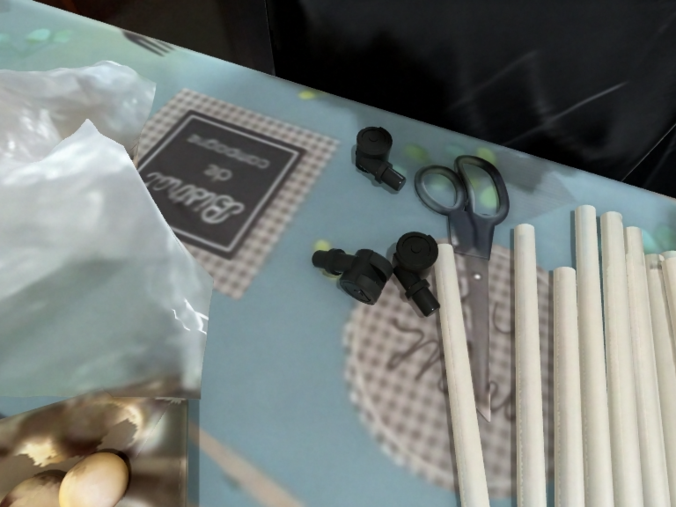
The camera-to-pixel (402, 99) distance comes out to 391 mm.
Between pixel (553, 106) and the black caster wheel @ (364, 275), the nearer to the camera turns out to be the black caster wheel @ (364, 275).
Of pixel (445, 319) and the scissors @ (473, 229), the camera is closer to pixel (445, 319).
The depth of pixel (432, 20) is 331 mm.
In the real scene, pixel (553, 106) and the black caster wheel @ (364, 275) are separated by 244 mm, point to point.
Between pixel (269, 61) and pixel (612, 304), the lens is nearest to pixel (612, 304).
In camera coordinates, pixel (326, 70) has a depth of 392 mm.
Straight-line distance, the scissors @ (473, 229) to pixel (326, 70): 232 mm.
